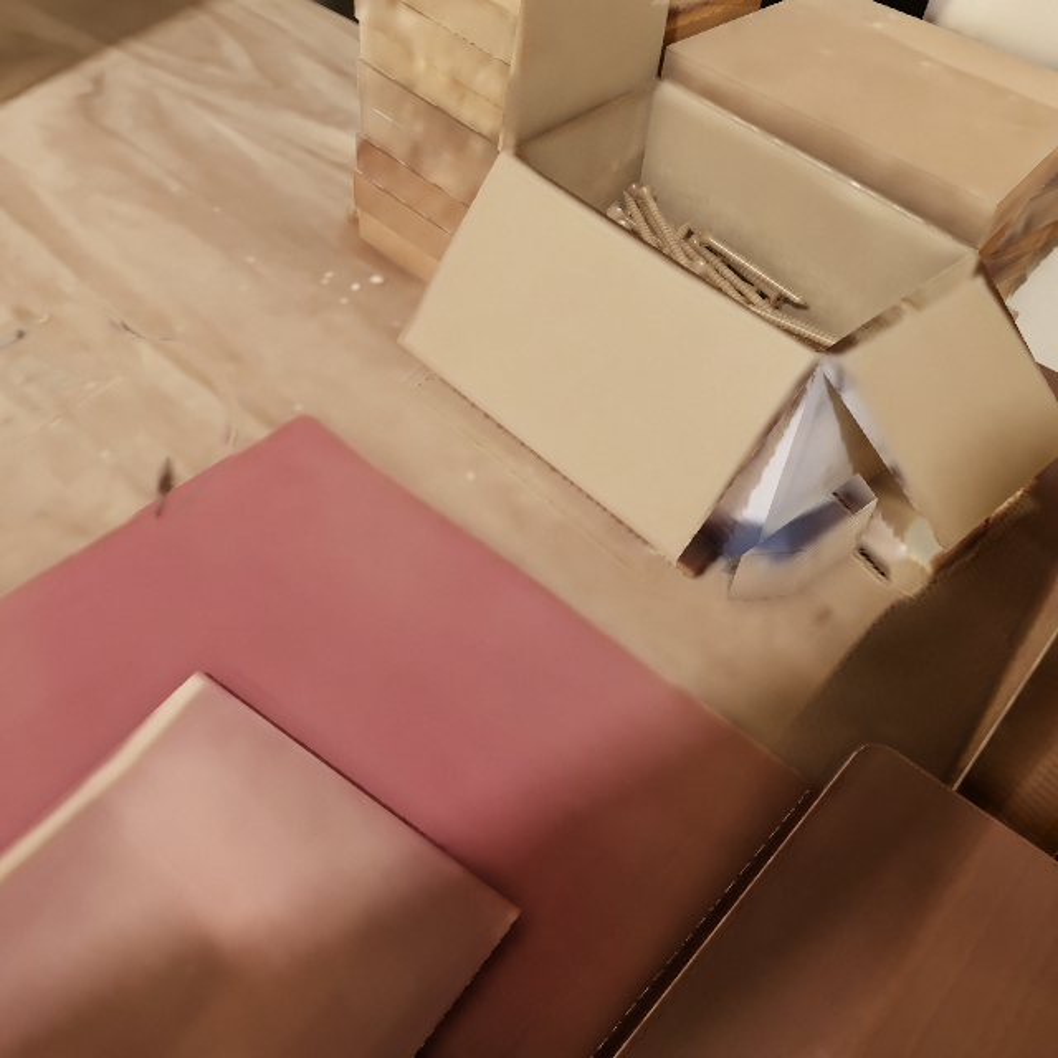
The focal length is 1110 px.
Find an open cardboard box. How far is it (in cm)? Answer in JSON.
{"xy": [650, 415], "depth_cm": 33.0}
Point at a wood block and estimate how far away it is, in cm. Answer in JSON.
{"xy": [432, 235], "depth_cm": 44.6}
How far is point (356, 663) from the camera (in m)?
0.333
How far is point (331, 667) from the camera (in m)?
0.332
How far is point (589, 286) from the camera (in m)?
0.344
